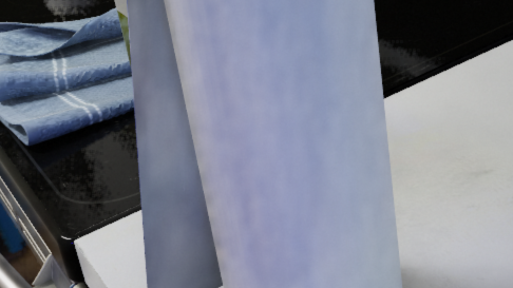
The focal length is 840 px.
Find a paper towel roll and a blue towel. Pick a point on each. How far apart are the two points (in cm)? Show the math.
Paper towel roll: pixel (290, 16), depth ≈ 36.9 cm
Blue towel: pixel (23, 85), depth ≈ 80.2 cm
Difference in the image plane ≈ 25.8 cm
Depth difference = 80.2 - 36.9 = 43.3 cm
Distance = √(difference in the image plane² + depth difference²) = √(25.8² + 43.3²) = 50.4 cm
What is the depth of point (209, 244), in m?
0.510
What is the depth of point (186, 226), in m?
0.494
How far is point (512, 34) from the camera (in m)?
0.813
